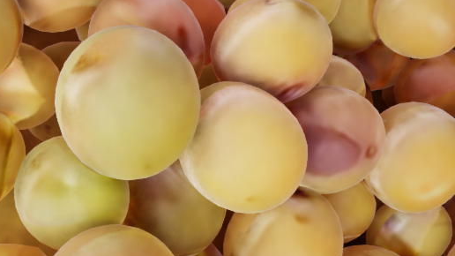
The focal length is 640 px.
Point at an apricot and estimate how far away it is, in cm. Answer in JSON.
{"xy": [136, 115], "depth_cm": 17.7}
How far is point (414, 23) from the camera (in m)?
0.29
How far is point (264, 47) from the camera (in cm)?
21.4
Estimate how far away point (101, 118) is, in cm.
17.7
